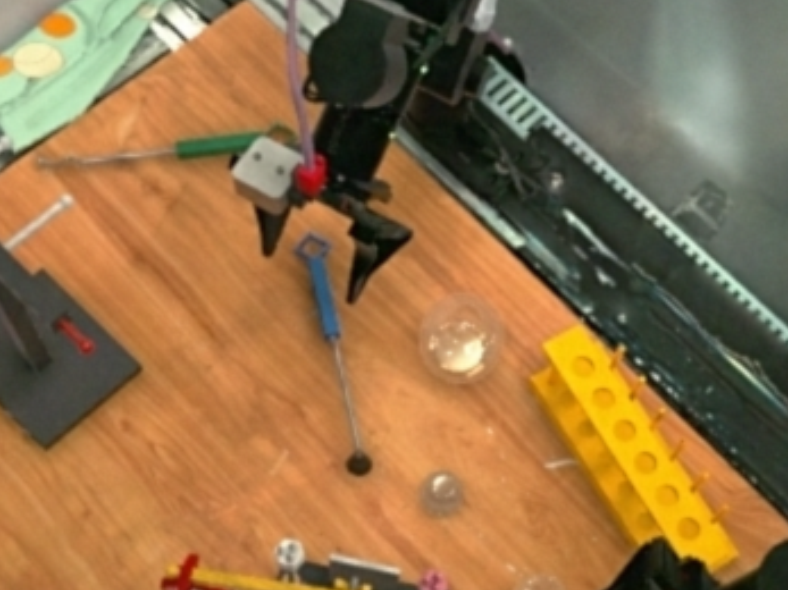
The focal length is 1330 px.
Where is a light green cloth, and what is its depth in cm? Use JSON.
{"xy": [1, 96], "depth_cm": 122.0}
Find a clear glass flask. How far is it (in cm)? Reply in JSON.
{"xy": [468, 321], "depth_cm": 120.8}
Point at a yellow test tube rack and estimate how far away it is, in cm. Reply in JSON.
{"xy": [571, 386], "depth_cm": 110.4}
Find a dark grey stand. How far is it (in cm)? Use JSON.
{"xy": [21, 346], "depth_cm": 110.1}
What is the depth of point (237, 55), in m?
1.276
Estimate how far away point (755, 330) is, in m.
1.239
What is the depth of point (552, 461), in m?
1.183
